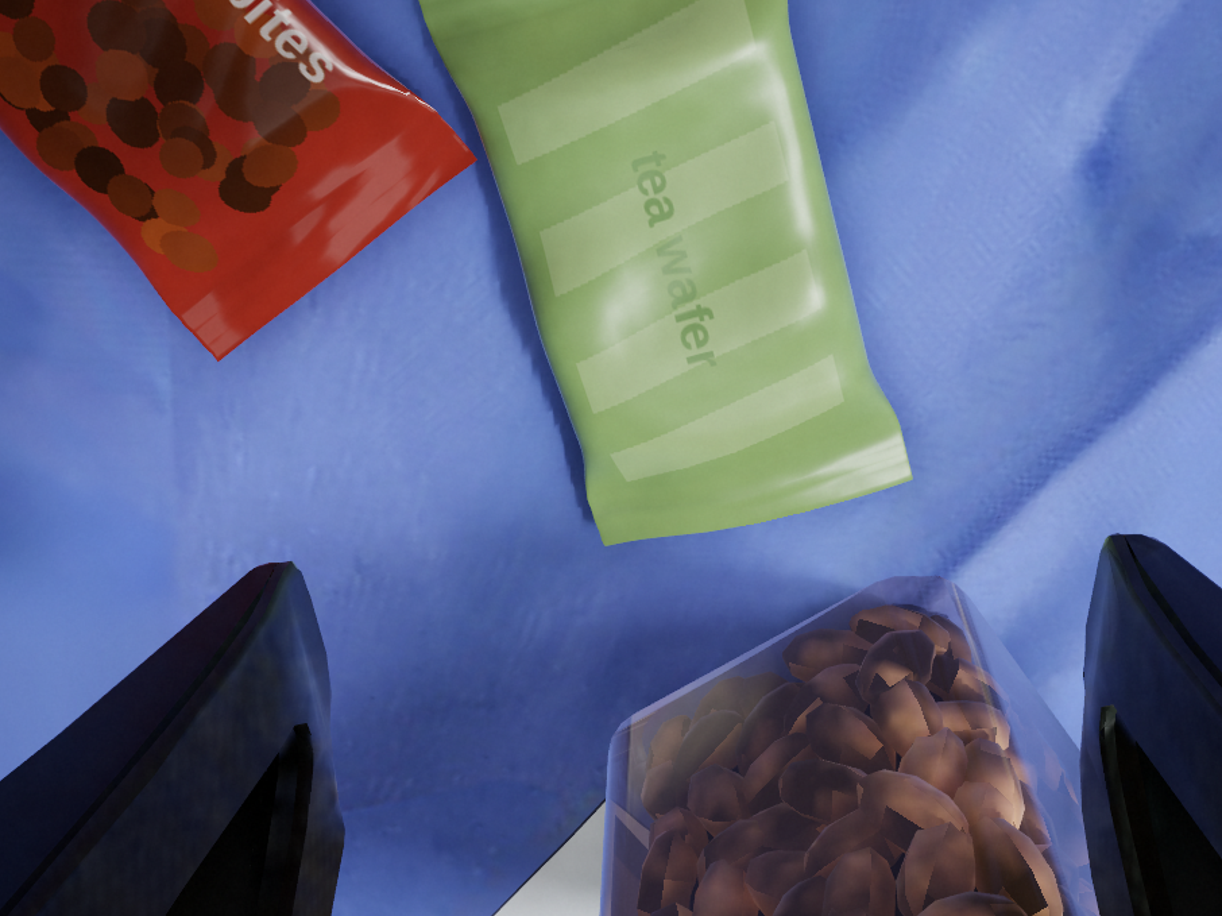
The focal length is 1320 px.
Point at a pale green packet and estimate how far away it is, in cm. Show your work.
Position in the image: (575, 37)
Edge pixels: (519, 257), (823, 176)
Apparent span = √((823 − 519)² + (257 − 176)²) = 315 px
Physical span ≈ 4.8 cm
Distance from the camera = focal length × physical span ÷ apparent span = 1320 × 4.8 ÷ 315 = 20.1 cm
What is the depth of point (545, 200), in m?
0.198
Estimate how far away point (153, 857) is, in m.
0.073
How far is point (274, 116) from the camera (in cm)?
19.2
